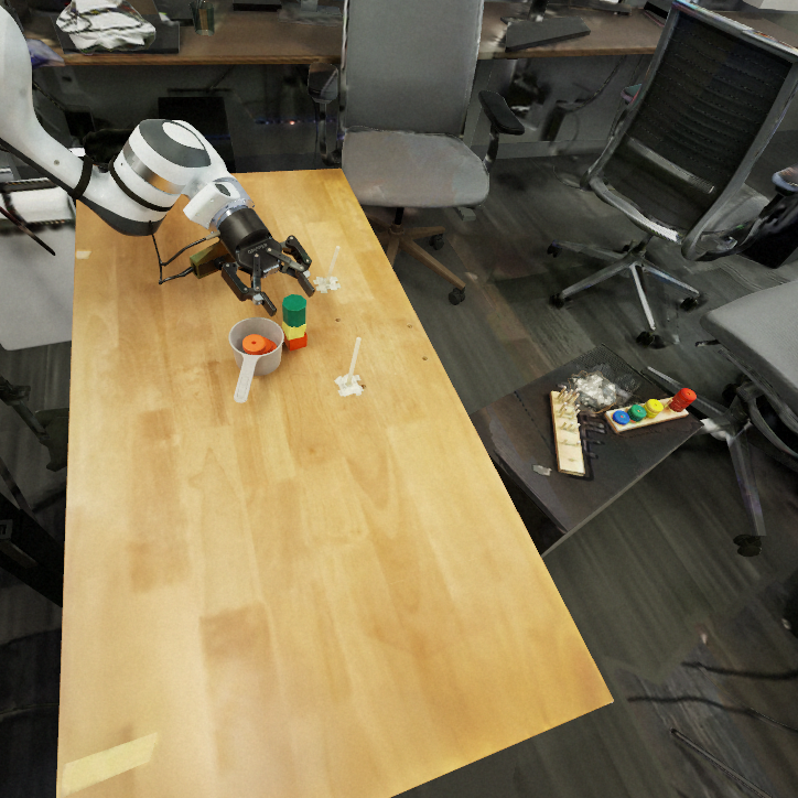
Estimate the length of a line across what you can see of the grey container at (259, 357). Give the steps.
Physical size ~ 7.2 cm
Edge pixels: (235, 360), (280, 356)
Apparent size = sqrt((280 - 235)**2 + (360 - 356)**2) = 45 px
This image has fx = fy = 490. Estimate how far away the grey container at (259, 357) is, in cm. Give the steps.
Distance = focal length * physical size / apparent size = 490 * 7.2 / 45 = 78.4 cm
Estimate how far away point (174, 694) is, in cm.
53.7
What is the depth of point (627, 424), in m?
1.141
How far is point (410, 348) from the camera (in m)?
0.890
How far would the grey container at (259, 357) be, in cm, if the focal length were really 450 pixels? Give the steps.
Distance = focal length * physical size / apparent size = 450 * 7.2 / 45 = 72.0 cm
